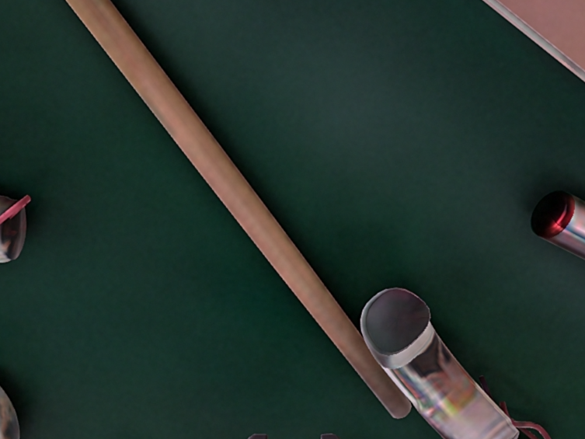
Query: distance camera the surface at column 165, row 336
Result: Around 15.5 centimetres.
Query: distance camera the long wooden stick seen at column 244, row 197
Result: Around 12.5 centimetres.
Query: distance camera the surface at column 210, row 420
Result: Around 17.4 centimetres.
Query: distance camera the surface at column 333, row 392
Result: Around 16.8 centimetres.
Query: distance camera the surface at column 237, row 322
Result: Around 15.3 centimetres.
